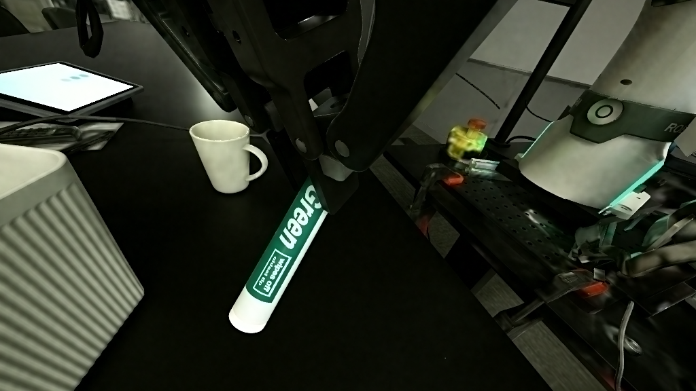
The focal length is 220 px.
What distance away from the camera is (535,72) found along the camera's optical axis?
568 mm

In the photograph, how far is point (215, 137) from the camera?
1.242ft

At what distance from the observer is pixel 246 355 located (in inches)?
8.42

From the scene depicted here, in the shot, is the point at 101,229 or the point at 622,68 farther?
the point at 622,68

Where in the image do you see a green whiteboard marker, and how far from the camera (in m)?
(240,315), 0.101 m

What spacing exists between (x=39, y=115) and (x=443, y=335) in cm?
80.9

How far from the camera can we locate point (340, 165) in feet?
0.234

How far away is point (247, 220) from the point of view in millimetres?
349

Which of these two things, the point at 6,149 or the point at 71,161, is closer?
the point at 6,149

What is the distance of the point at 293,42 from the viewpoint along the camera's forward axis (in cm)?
4.8

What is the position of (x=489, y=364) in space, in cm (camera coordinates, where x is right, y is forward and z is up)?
(15.5, 23.9, -18.5)

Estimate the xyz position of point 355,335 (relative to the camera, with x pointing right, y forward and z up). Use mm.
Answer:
(8, 242, -155)

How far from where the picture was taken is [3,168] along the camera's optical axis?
0.522 ft

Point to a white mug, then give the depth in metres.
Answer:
[232, 160], 0.345 metres

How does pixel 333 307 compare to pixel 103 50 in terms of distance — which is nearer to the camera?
pixel 333 307

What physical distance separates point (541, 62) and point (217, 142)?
0.767 m

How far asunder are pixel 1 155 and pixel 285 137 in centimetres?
22.6

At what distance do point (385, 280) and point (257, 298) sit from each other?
0.232 meters

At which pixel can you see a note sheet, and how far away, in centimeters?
(95, 129), 48.9 centimeters

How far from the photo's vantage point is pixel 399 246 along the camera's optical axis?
1.160ft
